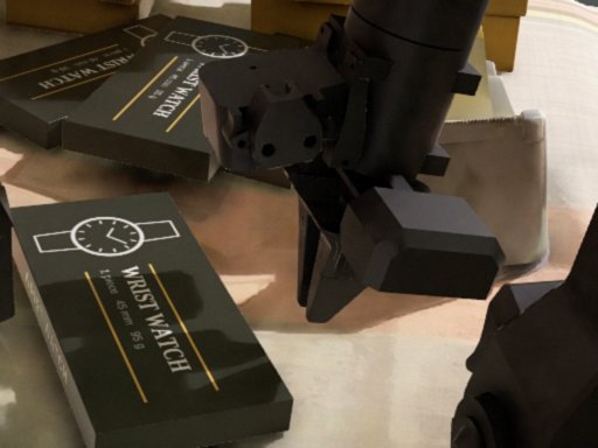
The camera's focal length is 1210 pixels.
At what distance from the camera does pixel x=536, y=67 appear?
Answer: approx. 0.964 m
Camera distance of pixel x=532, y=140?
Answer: approx. 0.663 m
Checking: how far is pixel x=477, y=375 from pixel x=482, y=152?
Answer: approx. 0.268 m
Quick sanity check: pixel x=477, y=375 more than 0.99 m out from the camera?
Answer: no
